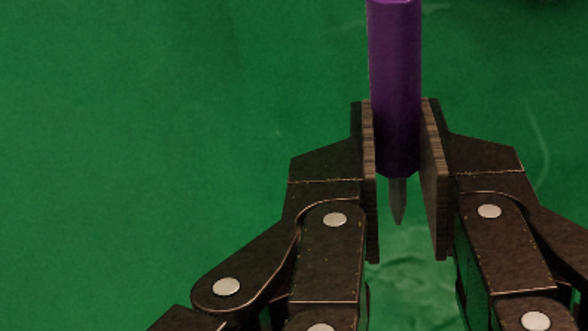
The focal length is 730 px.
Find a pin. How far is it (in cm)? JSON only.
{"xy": [396, 3], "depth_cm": 14.2}
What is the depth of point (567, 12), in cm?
32.0
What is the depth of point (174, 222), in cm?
31.0
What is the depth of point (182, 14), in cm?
32.7
